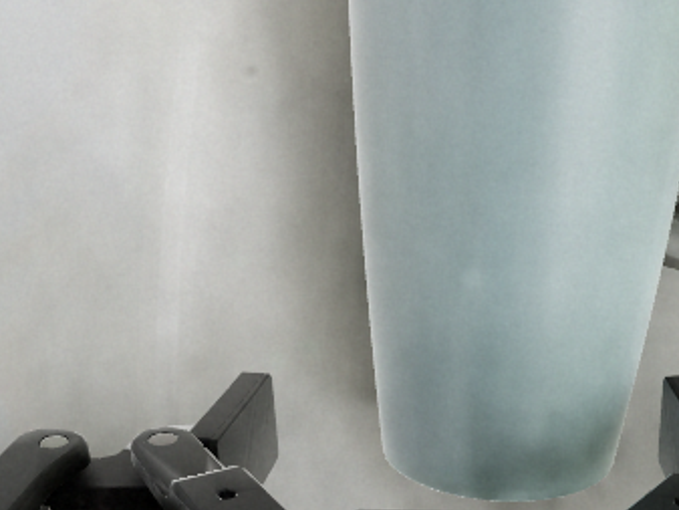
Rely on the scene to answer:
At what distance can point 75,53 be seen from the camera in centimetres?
19.0

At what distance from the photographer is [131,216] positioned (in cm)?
20.8

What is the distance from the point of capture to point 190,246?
21.5cm

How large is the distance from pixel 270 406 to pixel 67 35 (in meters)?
0.105

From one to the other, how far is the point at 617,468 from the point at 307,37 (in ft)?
0.487

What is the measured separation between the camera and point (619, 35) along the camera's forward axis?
0.417 ft

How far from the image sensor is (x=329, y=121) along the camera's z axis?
0.695ft

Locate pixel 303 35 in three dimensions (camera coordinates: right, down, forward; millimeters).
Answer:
(-11, -62, 214)

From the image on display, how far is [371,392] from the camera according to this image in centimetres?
20.9

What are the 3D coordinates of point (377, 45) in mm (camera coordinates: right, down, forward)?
(7, -41, 147)

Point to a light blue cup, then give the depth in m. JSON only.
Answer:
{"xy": [490, 357], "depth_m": 0.145}

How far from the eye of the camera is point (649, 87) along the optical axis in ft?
0.434

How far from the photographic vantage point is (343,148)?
0.692 feet
